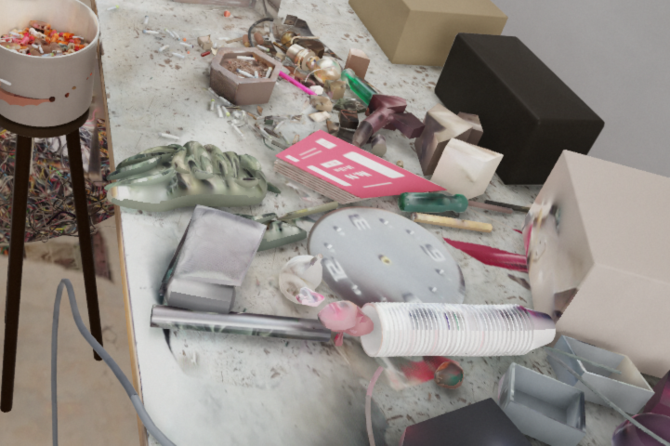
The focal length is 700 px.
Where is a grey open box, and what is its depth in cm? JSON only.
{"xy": [561, 402], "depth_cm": 73.0}
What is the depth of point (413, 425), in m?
0.659
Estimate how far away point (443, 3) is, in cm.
127.2
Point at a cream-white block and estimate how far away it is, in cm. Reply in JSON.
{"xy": [457, 165], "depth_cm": 97.6}
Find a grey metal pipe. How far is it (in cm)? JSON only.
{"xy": [278, 323], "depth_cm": 72.8}
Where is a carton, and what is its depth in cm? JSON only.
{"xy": [426, 0], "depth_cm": 126.7}
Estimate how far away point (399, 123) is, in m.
1.053
